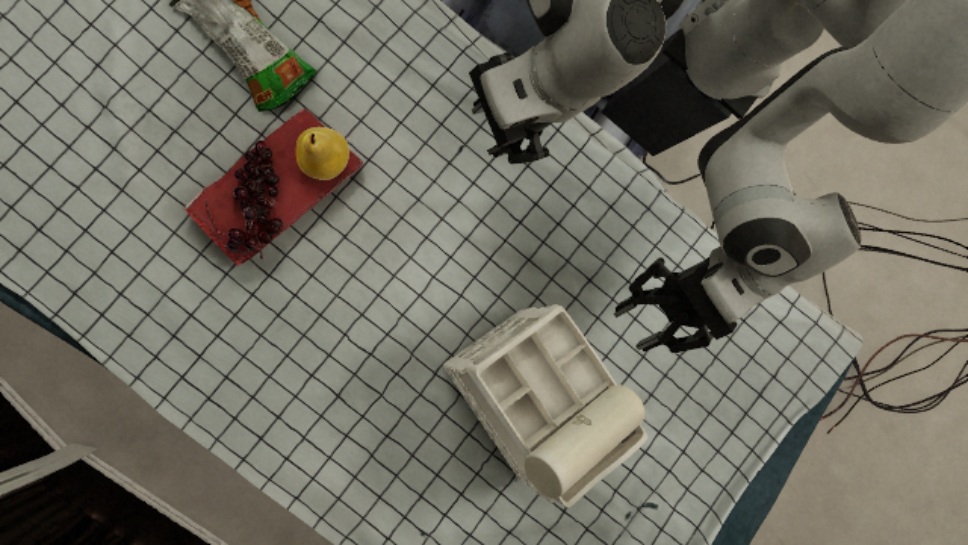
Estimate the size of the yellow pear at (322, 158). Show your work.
Real size ~ 7.3 cm
Edge pixels: (322, 127), (322, 180)
Size in pixels = 180 - 127 = 53 px
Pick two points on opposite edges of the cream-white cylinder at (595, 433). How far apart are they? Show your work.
Real size ~ 6.0 cm
Edge pixels: (579, 413), (610, 450)
Size in pixels = sqrt((610 - 579)**2 + (450 - 413)**2) = 48 px
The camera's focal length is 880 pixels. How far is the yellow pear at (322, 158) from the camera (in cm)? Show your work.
Distance = focal length * real size / size in pixels = 880 * 7.3 / 53 = 121.2 cm
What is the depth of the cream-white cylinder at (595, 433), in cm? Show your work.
Distance = focal length * real size / size in pixels = 880 * 6.0 / 48 = 110.0 cm
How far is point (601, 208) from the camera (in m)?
1.40
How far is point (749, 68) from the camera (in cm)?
132.8
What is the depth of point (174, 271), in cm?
126.8
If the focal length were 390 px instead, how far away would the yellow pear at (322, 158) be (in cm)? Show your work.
Distance = focal length * real size / size in pixels = 390 * 7.3 / 53 = 53.7 cm
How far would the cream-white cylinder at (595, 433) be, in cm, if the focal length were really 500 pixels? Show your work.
Distance = focal length * real size / size in pixels = 500 * 6.0 / 48 = 62.5 cm
